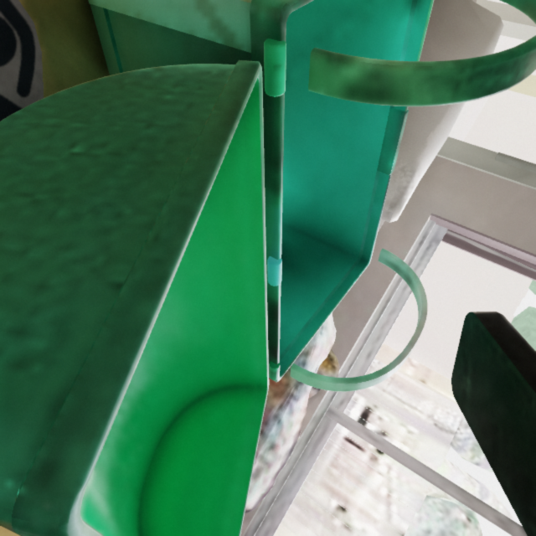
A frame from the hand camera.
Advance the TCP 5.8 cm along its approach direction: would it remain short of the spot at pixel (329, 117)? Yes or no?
Yes.
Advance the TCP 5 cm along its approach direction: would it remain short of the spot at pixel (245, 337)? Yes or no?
No.
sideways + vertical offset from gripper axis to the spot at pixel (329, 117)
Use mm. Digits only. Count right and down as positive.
[27, -33]
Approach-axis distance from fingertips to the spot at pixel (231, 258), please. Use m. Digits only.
0.014
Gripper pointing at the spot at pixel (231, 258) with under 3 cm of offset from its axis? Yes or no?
Yes.
